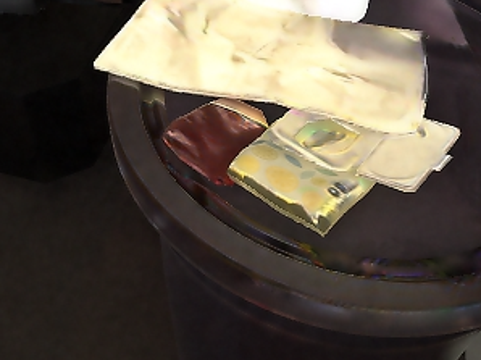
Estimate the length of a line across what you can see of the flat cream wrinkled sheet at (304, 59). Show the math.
Physical span ≈ 29.3 cm
Endpoints: (130, 18), (426, 89)
Apparent span = √((426 − 130)² + (89 − 18)²) = 304 px
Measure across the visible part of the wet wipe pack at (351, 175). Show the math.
Physical span ≈ 15.3 cm
Endpoints: (227, 168), (424, 180)
Apparent span = √((424 − 227)² + (180 − 168)²) = 197 px
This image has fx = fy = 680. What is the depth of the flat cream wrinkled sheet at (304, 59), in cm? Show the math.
Depth = focal length × physical span ÷ apparent span = 680 × 29.3 ÷ 304 = 65.5 cm
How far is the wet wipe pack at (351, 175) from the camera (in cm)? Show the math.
Depth = focal length × physical span ÷ apparent span = 680 × 15.3 ÷ 197 = 52.8 cm
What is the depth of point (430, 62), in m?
0.696
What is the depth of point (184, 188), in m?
0.567
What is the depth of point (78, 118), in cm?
109.4
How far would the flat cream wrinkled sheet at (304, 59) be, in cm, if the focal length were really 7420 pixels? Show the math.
Depth = focal length × physical span ÷ apparent span = 7420 × 29.3 ÷ 304 = 715.2 cm
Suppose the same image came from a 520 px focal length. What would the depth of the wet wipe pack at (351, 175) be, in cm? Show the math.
Depth = focal length × physical span ÷ apparent span = 520 × 15.3 ÷ 197 = 40.4 cm
